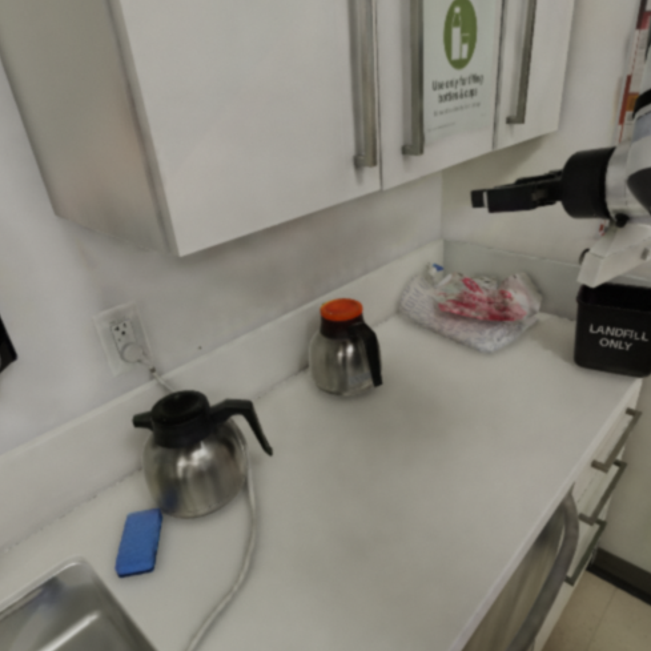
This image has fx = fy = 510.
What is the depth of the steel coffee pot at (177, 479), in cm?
80.7
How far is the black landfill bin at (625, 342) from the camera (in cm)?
114.6
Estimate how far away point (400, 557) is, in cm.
75.1
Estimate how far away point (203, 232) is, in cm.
55.3
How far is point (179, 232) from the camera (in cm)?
53.2
